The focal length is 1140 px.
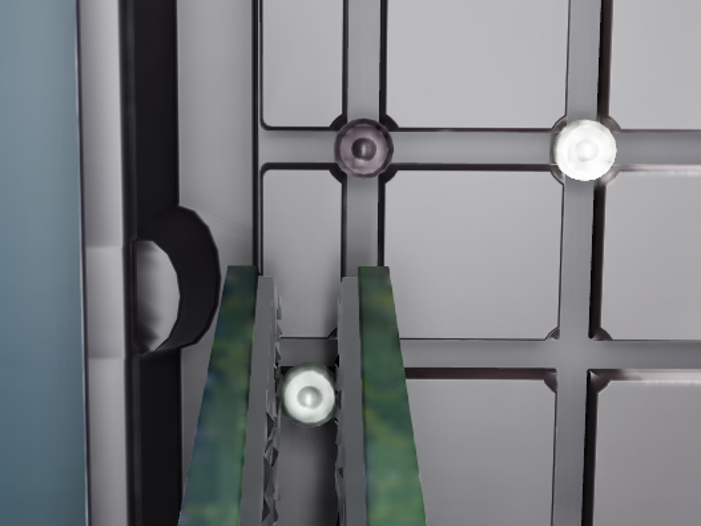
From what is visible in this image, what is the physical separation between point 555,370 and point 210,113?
0.07 meters

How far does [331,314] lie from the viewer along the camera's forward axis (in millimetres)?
168

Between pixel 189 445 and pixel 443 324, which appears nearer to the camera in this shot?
pixel 443 324

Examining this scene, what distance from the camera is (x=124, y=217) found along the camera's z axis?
0.529 feet

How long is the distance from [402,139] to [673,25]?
42 millimetres

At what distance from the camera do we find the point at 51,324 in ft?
0.61

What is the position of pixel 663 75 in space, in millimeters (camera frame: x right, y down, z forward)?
(45, -27, 163)

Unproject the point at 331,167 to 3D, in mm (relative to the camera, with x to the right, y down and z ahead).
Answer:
(-3, -14, 165)

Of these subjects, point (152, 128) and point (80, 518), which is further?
point (80, 518)

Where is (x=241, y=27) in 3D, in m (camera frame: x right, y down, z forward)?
(-0.017, -0.037, 0.177)

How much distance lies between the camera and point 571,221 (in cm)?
17.0

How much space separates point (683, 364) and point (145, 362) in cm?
8.2

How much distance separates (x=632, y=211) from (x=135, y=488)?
8.4 centimetres

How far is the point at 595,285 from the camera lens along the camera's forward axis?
0.17 m

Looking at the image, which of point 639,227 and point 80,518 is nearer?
point 639,227

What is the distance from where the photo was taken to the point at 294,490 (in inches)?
6.78

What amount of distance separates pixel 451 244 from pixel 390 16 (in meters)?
0.03

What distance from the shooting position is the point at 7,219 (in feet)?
0.60

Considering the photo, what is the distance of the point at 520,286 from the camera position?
0.17 metres

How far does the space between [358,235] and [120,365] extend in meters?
0.04

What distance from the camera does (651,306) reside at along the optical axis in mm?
168
